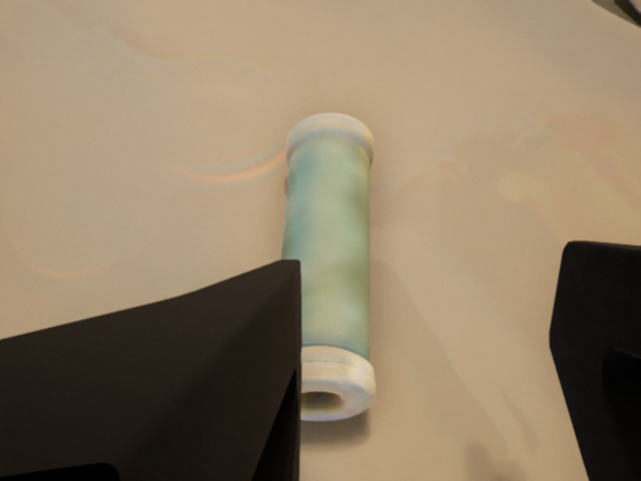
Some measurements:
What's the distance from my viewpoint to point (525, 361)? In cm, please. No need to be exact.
approximately 12 cm

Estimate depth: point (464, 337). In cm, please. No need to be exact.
approximately 12 cm

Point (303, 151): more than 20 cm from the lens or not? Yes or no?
no

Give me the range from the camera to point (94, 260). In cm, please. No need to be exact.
approximately 13 cm

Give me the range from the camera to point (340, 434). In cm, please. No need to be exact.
approximately 11 cm

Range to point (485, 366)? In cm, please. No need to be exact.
approximately 12 cm

